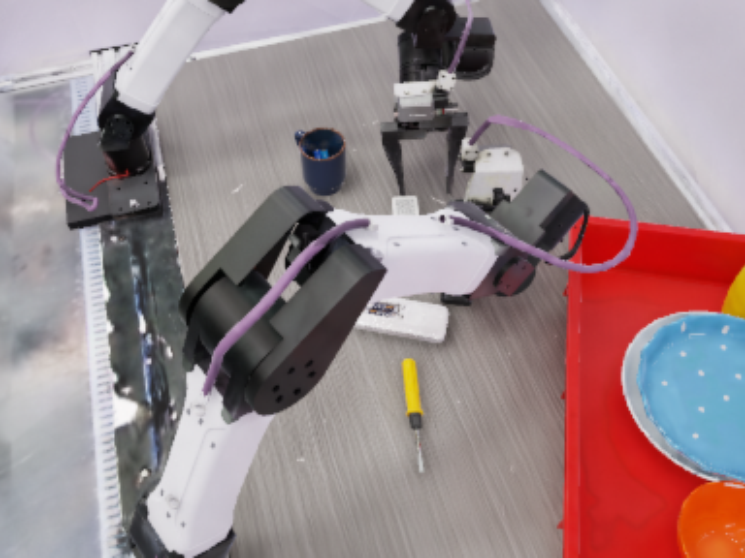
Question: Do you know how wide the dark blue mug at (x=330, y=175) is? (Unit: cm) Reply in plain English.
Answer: About 6.4 cm across.

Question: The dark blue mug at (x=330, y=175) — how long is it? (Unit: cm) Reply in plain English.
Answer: It's 9.5 cm long.

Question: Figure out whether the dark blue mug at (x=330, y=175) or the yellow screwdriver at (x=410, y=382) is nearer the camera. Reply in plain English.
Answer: The yellow screwdriver sits closer.

